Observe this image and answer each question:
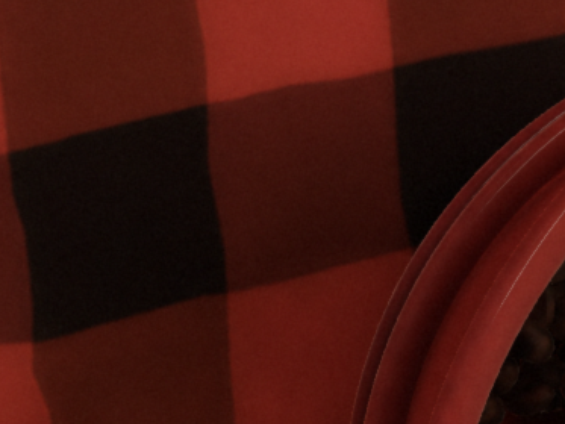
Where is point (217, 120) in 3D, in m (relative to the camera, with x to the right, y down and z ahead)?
(-0.014, -0.019, 0.258)

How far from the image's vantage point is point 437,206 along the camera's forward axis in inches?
10.64

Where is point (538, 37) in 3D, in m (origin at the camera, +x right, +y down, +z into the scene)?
(0.055, -0.038, 0.269)

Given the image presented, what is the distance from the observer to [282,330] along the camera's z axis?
26.8cm

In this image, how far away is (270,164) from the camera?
0.858ft

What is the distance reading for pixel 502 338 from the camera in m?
0.17

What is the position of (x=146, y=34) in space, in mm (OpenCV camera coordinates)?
(-28, -37, 253)

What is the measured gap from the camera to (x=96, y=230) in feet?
0.84

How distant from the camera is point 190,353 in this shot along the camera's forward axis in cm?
26.4

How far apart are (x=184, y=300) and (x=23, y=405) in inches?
1.57

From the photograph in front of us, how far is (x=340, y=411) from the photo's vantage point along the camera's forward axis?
0.895 feet

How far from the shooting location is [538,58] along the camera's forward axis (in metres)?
0.27

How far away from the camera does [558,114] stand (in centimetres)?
21.4
